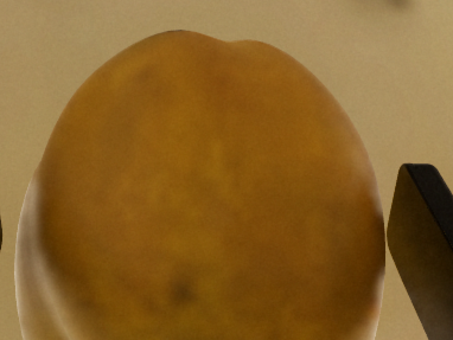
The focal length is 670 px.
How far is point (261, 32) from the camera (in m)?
0.231
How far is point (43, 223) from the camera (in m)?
0.131
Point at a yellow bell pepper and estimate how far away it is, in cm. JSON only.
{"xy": [238, 275], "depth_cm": 10.9}
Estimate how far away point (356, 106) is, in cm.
21.2
